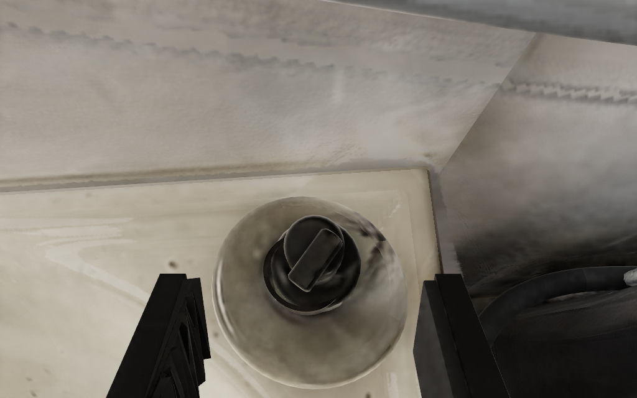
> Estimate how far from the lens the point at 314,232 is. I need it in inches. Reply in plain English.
Estimated at 5.2 inches.
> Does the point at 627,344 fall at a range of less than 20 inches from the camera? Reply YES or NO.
YES
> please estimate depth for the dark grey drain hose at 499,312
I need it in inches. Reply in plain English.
Its depth is about 18.0 inches.
